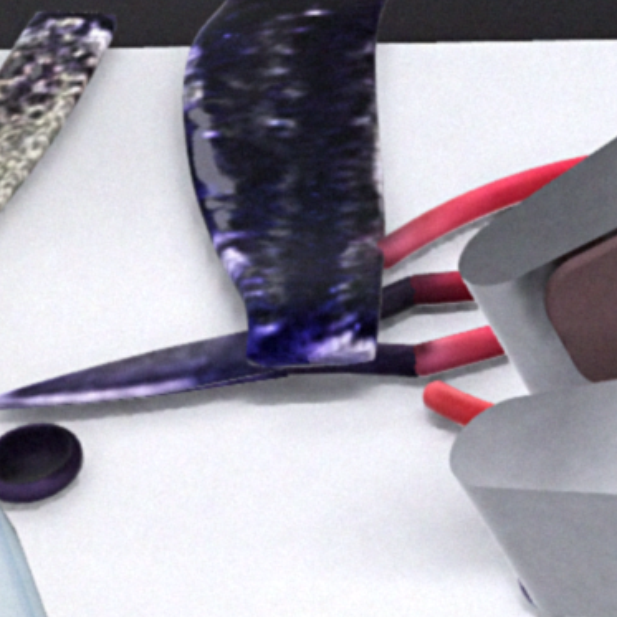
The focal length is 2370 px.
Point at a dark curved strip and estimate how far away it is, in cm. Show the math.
Location: (321, 277)
Opposite edges: (190, 169), (383, 173)
Apparent span = √((383 − 190)² + (173 − 169)²) = 193 px
Actual span ≈ 4.7 cm
Depth = focal length × actual span / apparent span = 2370 × 4.7 / 193 = 57.7 cm
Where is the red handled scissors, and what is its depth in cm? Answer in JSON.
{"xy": [220, 351], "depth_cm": 52.4}
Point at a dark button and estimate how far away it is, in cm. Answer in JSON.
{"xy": [20, 459], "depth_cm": 51.0}
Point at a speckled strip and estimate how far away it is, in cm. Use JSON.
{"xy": [38, 55], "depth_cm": 63.6}
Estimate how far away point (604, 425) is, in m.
0.39
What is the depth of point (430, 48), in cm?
61.9
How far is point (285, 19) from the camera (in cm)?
63.1
